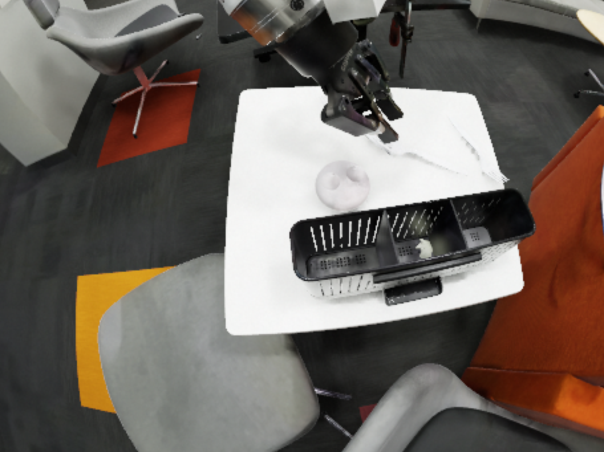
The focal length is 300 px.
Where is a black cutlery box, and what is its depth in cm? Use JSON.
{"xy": [499, 219], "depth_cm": 35.4}
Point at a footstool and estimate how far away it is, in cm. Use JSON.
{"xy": [225, 419], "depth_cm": 47.3}
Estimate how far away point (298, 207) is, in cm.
41.4
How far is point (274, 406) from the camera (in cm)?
49.8
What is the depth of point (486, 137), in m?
0.485
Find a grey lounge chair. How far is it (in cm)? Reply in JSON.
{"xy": [134, 29], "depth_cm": 118.0}
